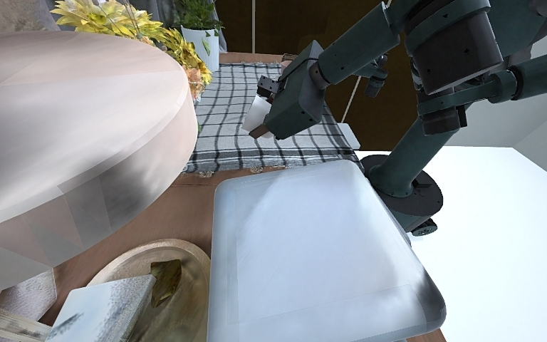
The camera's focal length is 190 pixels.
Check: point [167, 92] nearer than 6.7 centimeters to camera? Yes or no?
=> No
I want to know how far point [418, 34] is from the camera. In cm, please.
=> 17.6 centimeters
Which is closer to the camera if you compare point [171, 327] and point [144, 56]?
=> Point [144, 56]
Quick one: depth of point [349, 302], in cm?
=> 13.3 centimeters
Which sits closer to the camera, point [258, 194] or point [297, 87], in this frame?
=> Point [258, 194]
